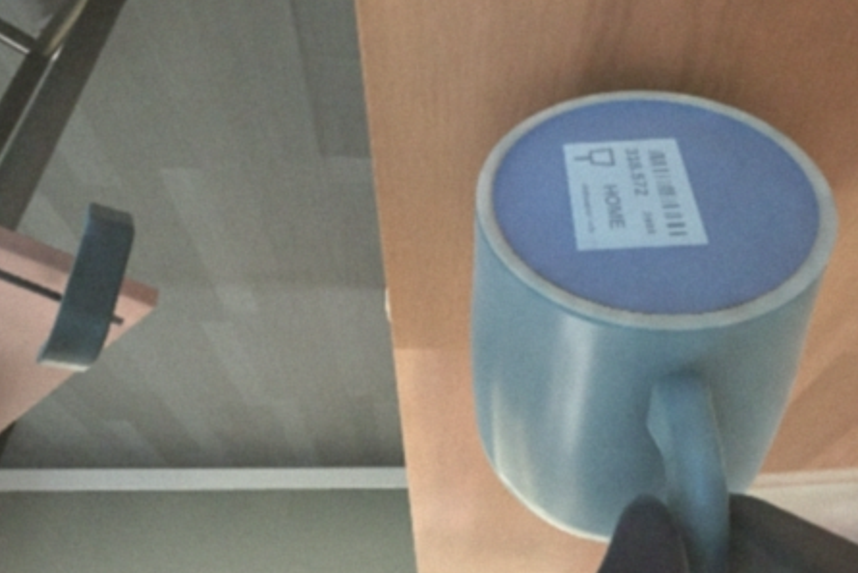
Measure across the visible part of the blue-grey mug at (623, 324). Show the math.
Actual size: about 11.4 cm
Endpoints: (564, 530), (690, 94)
Size in pixels = sqrt((690 - 564)^2 + (530 - 94)^2) = 454 px
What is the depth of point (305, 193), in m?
1.547
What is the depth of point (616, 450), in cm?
14.5
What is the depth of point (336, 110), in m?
1.351
